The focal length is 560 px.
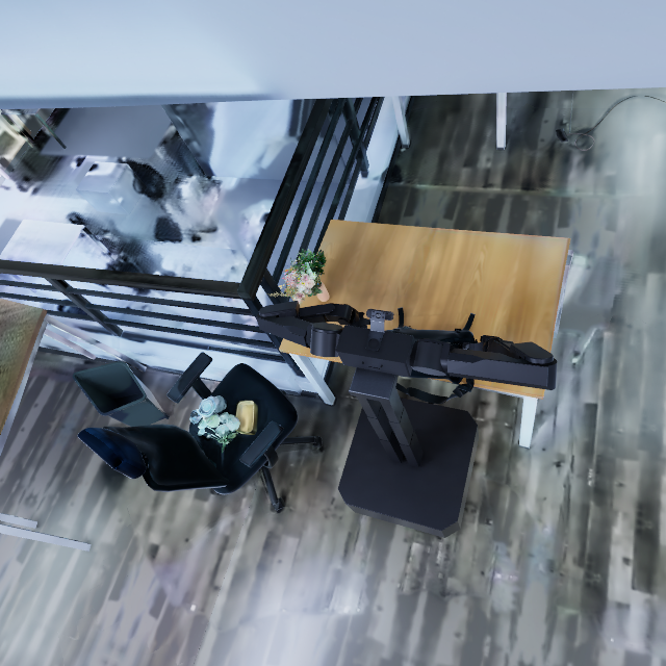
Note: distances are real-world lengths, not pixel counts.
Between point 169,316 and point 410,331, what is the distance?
146.2 cm

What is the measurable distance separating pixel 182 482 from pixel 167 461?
0.129 metres

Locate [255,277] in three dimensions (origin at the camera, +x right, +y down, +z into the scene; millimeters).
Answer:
(-363, -261, 2606)

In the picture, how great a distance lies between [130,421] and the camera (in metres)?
3.456

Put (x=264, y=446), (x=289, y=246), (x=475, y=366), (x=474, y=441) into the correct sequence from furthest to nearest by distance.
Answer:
(x=289, y=246) > (x=474, y=441) > (x=264, y=446) > (x=475, y=366)

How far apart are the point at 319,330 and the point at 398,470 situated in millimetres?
1091

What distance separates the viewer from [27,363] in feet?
10.003

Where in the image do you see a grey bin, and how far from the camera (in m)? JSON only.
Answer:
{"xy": [139, 408], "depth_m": 3.356}

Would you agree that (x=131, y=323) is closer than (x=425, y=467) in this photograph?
No

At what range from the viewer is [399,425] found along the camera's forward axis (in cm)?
223.7

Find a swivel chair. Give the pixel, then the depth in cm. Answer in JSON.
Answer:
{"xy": [167, 463], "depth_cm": 260.9}

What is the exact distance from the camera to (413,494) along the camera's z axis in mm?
2703

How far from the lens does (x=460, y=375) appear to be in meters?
1.863

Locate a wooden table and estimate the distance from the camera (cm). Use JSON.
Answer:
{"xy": [16, 355], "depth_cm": 305.7}

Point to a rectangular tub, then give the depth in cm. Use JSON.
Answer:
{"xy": [249, 423], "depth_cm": 288.4}

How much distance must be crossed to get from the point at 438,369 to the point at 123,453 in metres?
1.327

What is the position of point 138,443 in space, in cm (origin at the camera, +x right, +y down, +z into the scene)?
(-88.5, 50.5, 253.5)

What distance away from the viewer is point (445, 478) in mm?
2702

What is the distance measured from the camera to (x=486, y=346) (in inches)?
82.39

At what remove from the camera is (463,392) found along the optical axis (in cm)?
238.3

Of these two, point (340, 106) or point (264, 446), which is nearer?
point (264, 446)
